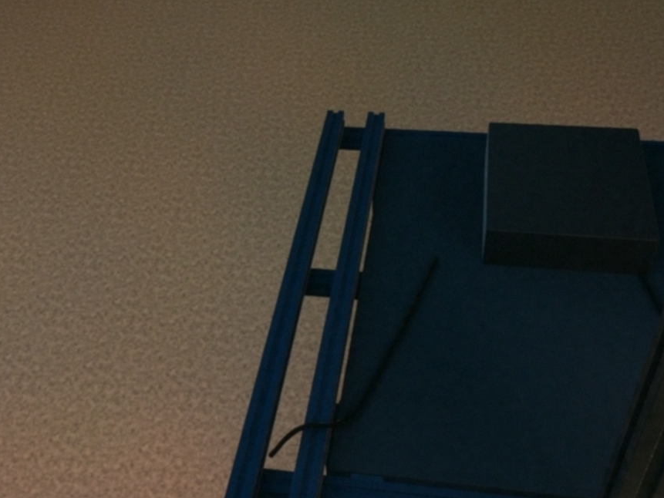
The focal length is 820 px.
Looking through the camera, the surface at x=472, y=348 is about 42.7 inches away.
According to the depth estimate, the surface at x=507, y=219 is 45.7 inches from the camera.
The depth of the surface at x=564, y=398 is 40.2 inches.
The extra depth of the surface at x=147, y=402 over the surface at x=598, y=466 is 37.9 inches.
